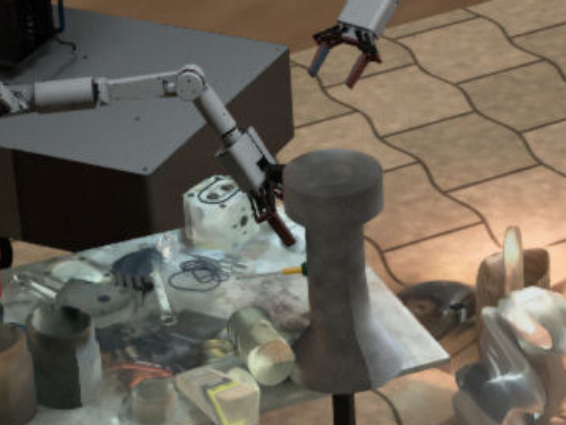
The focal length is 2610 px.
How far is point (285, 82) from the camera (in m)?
5.00
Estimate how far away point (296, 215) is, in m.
3.94
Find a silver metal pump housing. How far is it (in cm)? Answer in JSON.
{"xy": [226, 223], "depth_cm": 442.2}
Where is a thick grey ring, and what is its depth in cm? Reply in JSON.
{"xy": [154, 405], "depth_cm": 399.5}
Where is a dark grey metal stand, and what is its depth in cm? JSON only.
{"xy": [310, 191], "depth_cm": 391.5}
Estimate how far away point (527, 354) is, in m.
4.43
